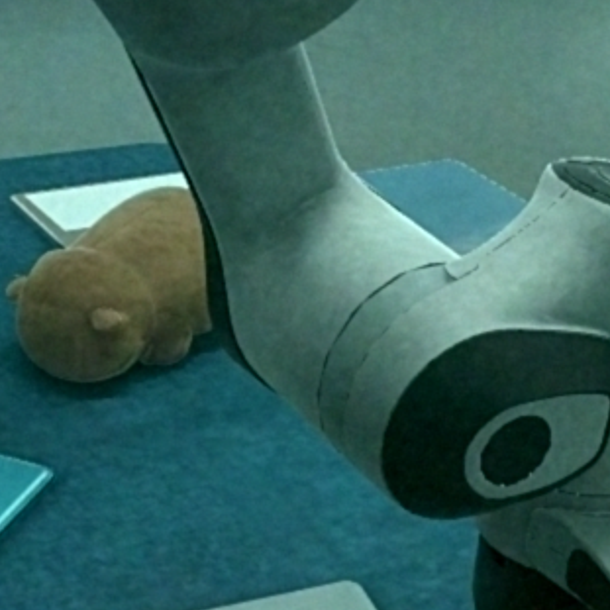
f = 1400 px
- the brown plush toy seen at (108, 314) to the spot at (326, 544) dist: 26 cm
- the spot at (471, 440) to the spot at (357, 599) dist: 45 cm
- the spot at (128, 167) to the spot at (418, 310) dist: 110 cm
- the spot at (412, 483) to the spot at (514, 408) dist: 5 cm
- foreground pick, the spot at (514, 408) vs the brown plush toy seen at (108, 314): The spot at (514, 408)
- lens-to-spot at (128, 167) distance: 160 cm
